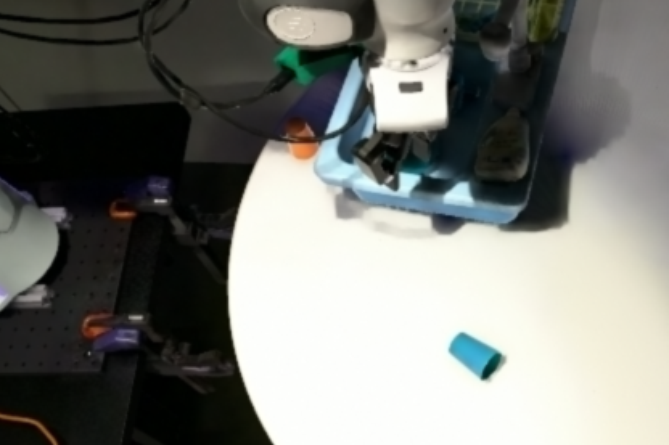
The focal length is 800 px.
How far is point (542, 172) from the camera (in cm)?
106.0
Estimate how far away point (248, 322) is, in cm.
103.3
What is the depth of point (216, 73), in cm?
205.7
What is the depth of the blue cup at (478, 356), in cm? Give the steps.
True size ≈ 6.3 cm
Edges: (453, 340), (496, 369)
Apparent size = √((496 - 453)² + (369 - 340)²) = 52 px
Depth = focal length · true size / apparent size = 800 · 6.3 / 52 = 96.9 cm
